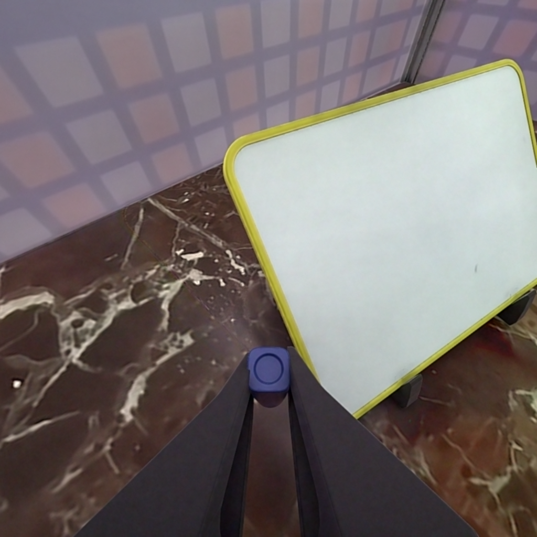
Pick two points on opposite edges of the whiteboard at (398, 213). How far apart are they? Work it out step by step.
Real span ≈ 21.2 cm
Opposite edges: (365, 100), (440, 355)
Span in pixels = sqrt((440 - 365)^2 + (355 - 100)^2) = 266 px
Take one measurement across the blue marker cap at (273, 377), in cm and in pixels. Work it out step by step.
Real span ≈ 1.5 cm
Opposite edges: (249, 377), (290, 377)
Span in pixels = 290 - 249 = 41 px
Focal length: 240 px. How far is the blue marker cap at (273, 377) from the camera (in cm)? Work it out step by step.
Distance = focal length * real span / span in pixels = 240 * 1.5 / 41 = 8.8 cm
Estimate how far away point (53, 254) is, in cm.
31.9
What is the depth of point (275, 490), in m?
0.179
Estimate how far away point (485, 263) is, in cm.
22.3
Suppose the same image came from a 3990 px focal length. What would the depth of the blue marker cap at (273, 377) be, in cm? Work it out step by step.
Distance = focal length * real span / span in pixels = 3990 * 1.5 / 41 = 146.0 cm
